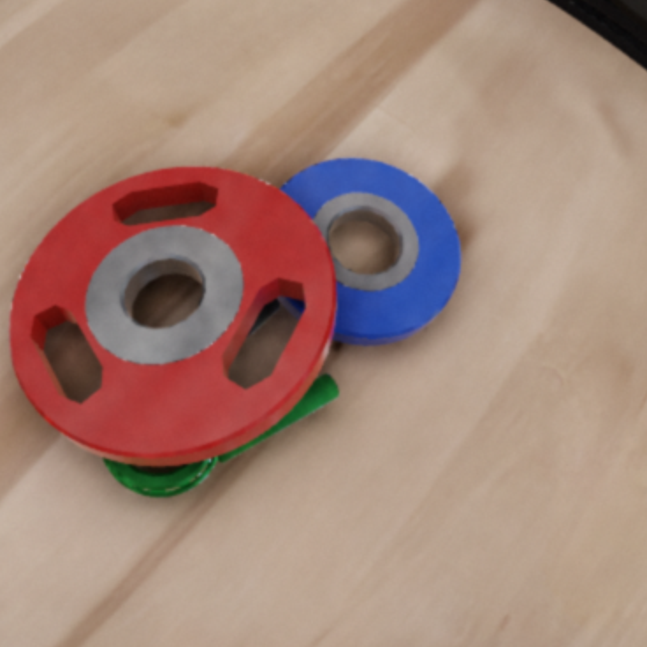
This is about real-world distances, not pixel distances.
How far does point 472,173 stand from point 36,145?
15.9cm

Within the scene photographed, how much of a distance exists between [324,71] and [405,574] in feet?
0.59

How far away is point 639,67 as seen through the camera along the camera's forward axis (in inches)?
10.22

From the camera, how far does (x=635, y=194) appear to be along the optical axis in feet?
0.75

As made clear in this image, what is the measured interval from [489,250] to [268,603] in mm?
134

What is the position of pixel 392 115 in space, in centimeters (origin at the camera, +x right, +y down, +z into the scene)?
(2.8, -7.8, 22.4)

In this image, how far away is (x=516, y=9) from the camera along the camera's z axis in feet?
0.85

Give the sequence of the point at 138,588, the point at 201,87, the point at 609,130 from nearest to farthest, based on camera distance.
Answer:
1. the point at 138,588
2. the point at 201,87
3. the point at 609,130

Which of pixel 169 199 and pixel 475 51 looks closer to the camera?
pixel 169 199

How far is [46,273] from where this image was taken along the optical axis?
17.1cm

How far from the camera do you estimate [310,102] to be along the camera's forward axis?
0.726 ft

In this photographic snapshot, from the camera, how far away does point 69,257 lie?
174mm

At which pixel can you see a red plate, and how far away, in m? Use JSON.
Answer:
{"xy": [248, 264], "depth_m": 0.170}

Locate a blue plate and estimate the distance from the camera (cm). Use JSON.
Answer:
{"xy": [428, 275], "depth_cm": 19.1}

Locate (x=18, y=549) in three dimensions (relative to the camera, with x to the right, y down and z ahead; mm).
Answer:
(-86, 66, 154)

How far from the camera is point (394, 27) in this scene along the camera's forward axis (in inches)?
9.55

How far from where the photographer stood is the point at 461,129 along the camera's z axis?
0.23 metres

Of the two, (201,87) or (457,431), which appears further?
(201,87)

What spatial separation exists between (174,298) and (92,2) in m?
0.15
